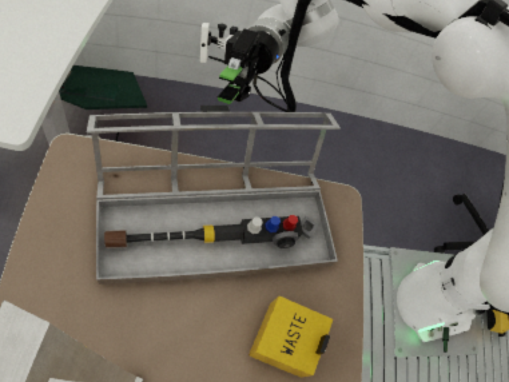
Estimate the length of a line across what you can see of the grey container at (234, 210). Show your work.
Real size ≈ 26.5 cm
Edges: (212, 105), (223, 276)
Apparent size = sqrt((223 - 212)^2 + (276 - 105)^2) = 171 px
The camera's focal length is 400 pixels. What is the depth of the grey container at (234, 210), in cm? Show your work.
Depth = focal length * real size / apparent size = 400 * 26.5 / 171 = 62.0 cm
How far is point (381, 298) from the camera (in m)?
0.80
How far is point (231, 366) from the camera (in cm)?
55.9
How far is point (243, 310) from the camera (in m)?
0.60
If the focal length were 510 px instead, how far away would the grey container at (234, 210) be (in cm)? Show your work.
Depth = focal length * real size / apparent size = 510 * 26.5 / 171 = 79.0 cm
